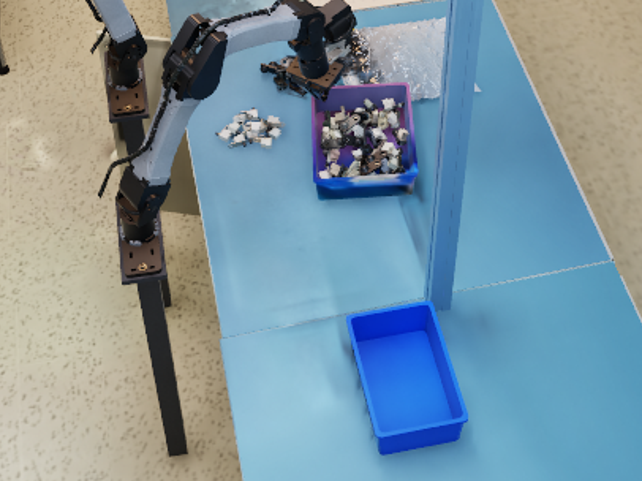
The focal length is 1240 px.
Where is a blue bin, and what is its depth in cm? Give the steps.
Position in the image: (418, 399)
Edge pixels: (390, 307), (426, 446)
Span in the image = √((426 - 390)² + (446 - 307)²) = 144 px
Real span ≈ 24.4 cm
Depth = focal length × real span / span in the image = 1240 × 24.4 / 144 = 210.1 cm
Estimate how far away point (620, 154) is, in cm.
360.8
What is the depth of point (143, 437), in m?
2.964
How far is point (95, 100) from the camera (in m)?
3.775
